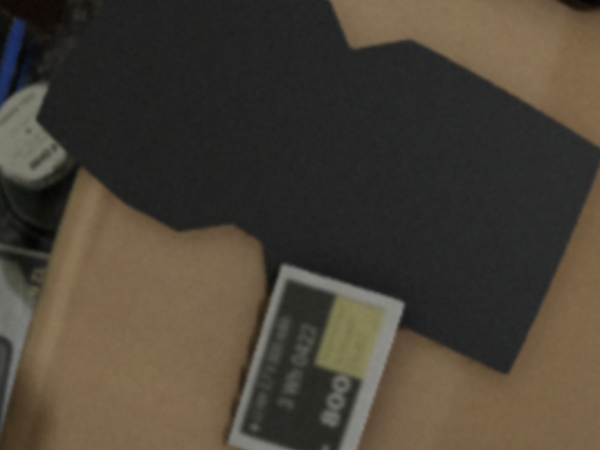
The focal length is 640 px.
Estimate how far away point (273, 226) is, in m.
0.171
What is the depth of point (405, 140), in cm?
17.0
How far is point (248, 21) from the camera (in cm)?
17.2
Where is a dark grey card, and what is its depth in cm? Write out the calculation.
Position in the image: (344, 185)
Opposite edges: (263, 260), (368, 45)
Apparent size = sqrt((368 - 263)**2 + (260 - 45)**2) = 239 px
Actual size ~ 6.7 cm
Distance from the camera = focal length * actual size / apparent size = 640 * 6.7 / 239 = 17.9 cm
